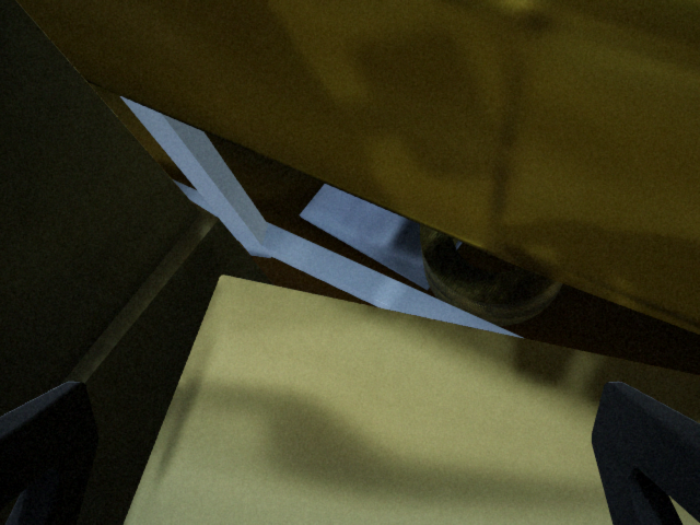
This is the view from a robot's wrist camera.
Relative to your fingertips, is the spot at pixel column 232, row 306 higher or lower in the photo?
The spot at pixel column 232, row 306 is higher in the photo.

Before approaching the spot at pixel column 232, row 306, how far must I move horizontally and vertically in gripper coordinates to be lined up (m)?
In the end effector's frame, pointing the fingers straight at the spot at pixel column 232, row 306 calls for a shift of 0.055 m to the left and 0.084 m down.

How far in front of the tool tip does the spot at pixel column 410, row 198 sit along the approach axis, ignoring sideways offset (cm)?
Approximately 17.8 cm.

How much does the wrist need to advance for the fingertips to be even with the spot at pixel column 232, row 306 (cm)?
Something like 16.3 cm.

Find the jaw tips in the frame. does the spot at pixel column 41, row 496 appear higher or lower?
The spot at pixel column 41, row 496 is lower in the frame.

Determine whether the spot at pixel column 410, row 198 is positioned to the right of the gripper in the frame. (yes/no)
Yes

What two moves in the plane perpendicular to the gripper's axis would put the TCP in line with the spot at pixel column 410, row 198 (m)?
Move the gripper 0.029 m to the right and 0.035 m down.

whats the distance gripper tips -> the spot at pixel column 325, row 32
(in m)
Looks like 0.139 m.

